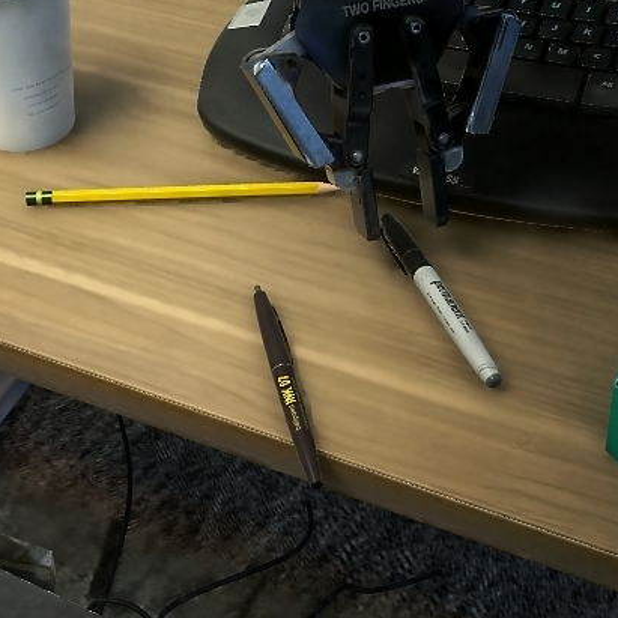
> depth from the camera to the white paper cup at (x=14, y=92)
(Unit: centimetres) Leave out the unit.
82.0
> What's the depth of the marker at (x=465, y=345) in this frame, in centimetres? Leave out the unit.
69.5
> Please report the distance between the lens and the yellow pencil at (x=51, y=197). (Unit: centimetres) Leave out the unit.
80.6
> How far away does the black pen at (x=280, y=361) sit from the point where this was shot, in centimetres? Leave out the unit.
69.1
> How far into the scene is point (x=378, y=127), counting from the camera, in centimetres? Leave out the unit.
80.8
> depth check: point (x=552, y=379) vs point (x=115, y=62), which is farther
point (x=115, y=62)
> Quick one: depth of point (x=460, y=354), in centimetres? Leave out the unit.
70.4
